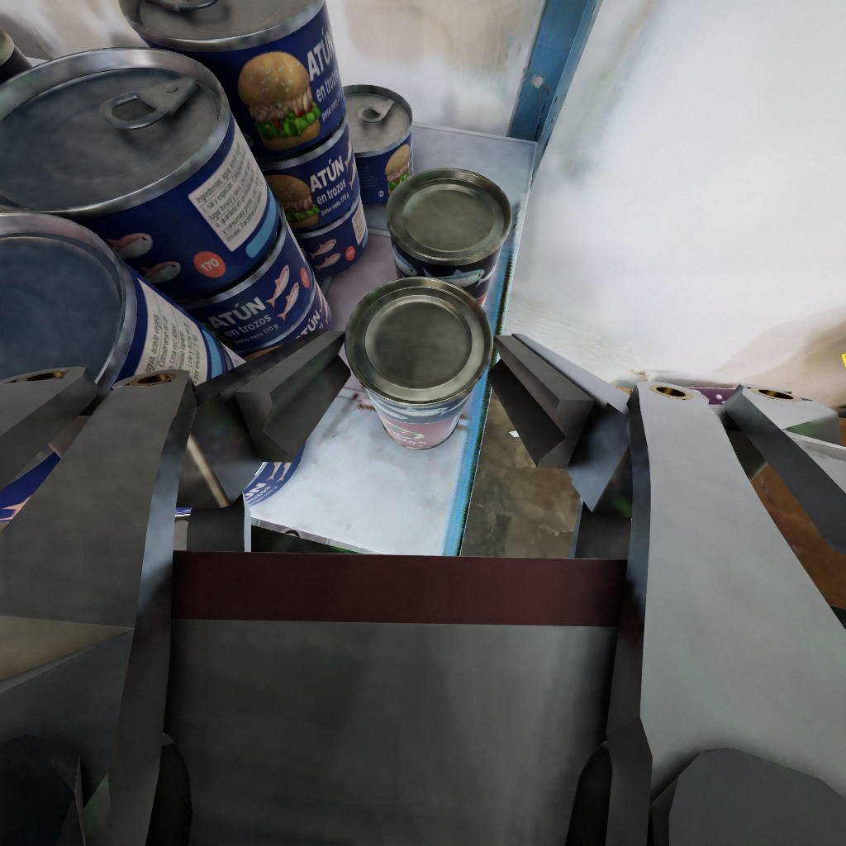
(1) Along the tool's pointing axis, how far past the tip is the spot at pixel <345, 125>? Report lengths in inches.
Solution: 3.9 inches along the approach axis.
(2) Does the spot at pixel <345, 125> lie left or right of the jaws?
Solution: The answer is left.
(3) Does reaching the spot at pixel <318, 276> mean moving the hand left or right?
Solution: Left, no doubt.
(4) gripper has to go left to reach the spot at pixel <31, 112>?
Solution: yep
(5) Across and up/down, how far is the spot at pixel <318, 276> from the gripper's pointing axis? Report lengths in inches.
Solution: Go 3.3 inches left and 1.1 inches up.
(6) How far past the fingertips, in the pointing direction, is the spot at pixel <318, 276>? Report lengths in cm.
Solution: 11.9 centimetres in the pointing direction.
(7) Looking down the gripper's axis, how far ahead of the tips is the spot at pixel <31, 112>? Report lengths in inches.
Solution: About 0.9 inches.
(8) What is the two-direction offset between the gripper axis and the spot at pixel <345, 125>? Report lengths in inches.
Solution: Go 1.7 inches left and 4.1 inches up.
